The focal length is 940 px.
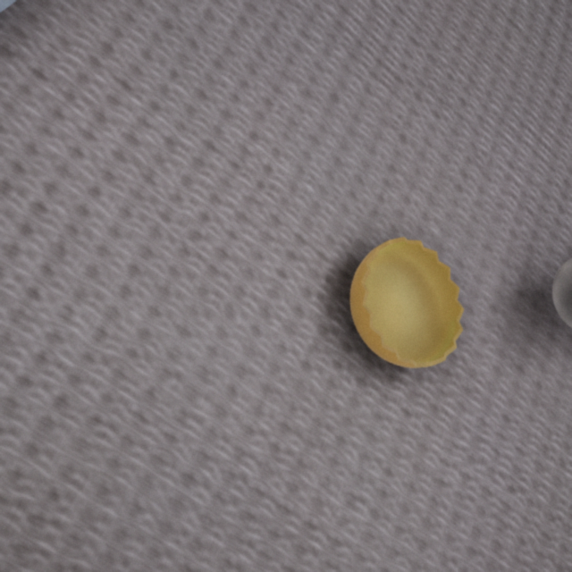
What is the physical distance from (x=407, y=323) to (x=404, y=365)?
2.7cm

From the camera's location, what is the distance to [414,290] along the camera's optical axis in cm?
35.0

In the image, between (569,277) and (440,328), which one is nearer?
(440,328)

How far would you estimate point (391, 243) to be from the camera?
333mm

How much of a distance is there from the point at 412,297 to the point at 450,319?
1.6 centimetres

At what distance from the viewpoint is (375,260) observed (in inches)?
13.34

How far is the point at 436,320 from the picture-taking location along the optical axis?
0.348 metres

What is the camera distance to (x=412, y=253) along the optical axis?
1.127 ft

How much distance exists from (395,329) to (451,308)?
0.074 feet

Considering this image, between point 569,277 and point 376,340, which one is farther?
point 569,277

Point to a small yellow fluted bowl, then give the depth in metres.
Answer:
[421,323], 0.348 metres

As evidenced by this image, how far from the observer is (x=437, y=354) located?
33.6 centimetres

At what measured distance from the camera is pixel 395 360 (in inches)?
12.65

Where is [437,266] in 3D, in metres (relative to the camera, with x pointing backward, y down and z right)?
(-0.345, -0.007, 0.056)

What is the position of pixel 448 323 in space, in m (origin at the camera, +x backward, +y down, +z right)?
(-0.345, 0.014, 0.060)

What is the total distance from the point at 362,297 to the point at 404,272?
0.037 meters

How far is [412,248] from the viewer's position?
341 mm

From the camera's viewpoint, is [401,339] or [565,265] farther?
[565,265]
